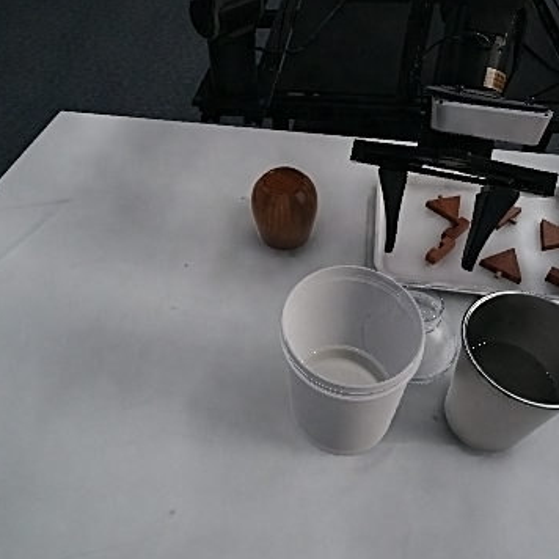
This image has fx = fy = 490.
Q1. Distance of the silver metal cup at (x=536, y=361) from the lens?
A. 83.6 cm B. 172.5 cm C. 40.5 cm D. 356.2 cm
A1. C

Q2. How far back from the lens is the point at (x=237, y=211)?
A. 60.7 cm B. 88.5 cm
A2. A

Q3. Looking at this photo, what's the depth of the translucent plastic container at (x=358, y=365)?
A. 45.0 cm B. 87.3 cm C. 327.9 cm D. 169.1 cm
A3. A

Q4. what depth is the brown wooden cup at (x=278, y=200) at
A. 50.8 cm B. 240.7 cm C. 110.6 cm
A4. A

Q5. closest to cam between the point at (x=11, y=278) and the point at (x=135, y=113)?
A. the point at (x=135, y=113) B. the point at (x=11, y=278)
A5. B

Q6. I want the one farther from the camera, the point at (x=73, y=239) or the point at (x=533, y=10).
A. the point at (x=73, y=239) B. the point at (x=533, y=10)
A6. B

